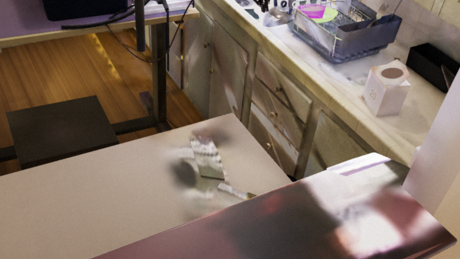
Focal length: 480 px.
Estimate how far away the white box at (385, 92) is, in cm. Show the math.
Physical size ~ 22.1 cm
Edges: (378, 116), (396, 57)
Size in pixels = sqrt((396 - 378)**2 + (116 - 57)**2) = 62 px
Depth = focal length * physical size / size in pixels = 480 * 22.1 / 62 = 171.1 cm
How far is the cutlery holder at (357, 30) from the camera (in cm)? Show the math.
Physical size ~ 11.5 cm
Edges: (365, 20), (371, 48)
Size in pixels = sqrt((371 - 365)**2 + (48 - 20)**2) = 29 px
Depth = focal length * physical size / size in pixels = 480 * 11.5 / 29 = 190.3 cm
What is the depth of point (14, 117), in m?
2.580
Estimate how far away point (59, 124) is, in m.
2.577
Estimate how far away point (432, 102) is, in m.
1.820
